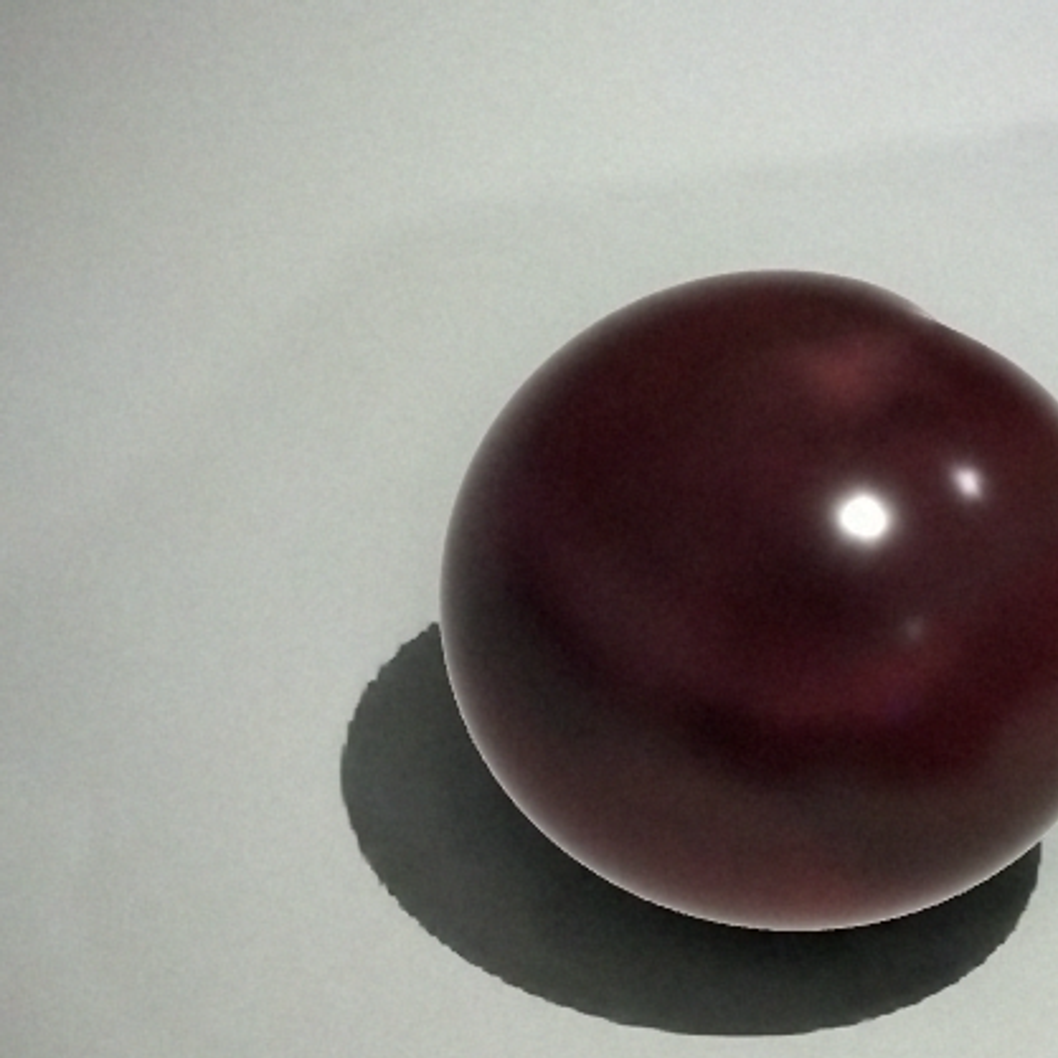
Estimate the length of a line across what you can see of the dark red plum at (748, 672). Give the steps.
Physical size ~ 4.9 cm
Endpoints: (623, 887), (951, 329)
Size in pixels = sqrt((951 - 623)**2 + (887 - 329)**2) = 647 px
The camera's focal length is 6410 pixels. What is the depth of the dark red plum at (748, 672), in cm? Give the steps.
Depth = focal length * physical size / size in pixels = 6410 * 4.9 / 647 = 48.5 cm
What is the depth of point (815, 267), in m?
0.568
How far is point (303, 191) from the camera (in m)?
0.567
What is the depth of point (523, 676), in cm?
47.9
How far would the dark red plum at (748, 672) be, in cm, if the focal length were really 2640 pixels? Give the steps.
Depth = focal length * physical size / size in pixels = 2640 * 4.9 / 647 = 20.0 cm
